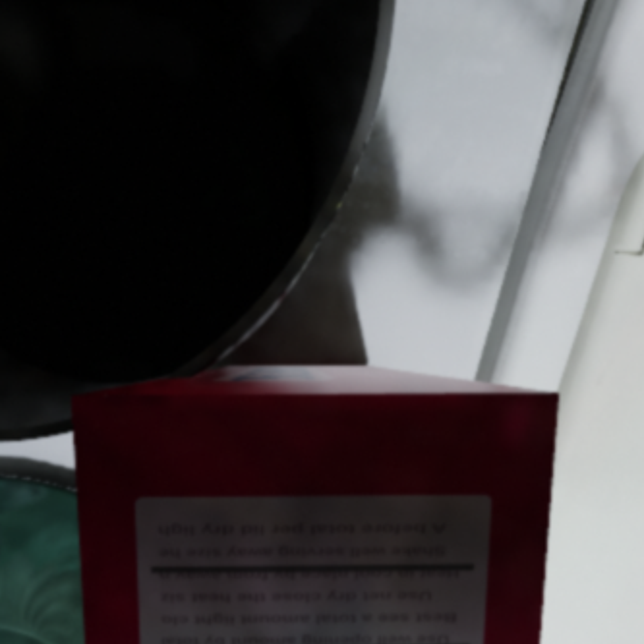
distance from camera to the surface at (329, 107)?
16.0 centimetres
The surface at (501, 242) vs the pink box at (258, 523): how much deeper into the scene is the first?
15.9 centimetres
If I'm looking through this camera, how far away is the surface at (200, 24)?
20.7 centimetres
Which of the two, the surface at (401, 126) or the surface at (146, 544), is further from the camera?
the surface at (401, 126)
